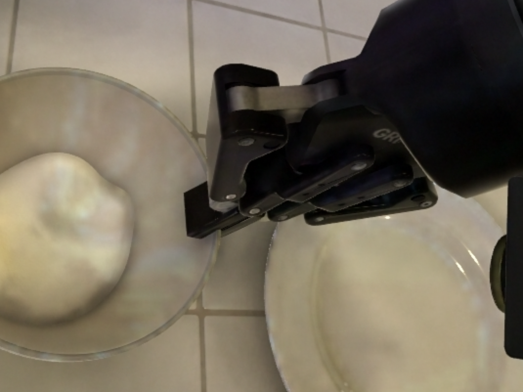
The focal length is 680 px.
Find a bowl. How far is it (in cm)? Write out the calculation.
Location: (12, 106)
Endpoints: (73, 68), (73, 361)
Size in pixels = 361 − 68 = 293 px
Real size ≈ 12.5 cm
Distance from the camera = focal length × real size ÷ size in pixels = 680 × 12.5 ÷ 293 = 29.0 cm
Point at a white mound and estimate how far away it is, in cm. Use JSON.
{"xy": [48, 206], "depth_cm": 31.3}
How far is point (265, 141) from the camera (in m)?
0.221
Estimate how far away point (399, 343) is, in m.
0.415
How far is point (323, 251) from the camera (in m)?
0.415
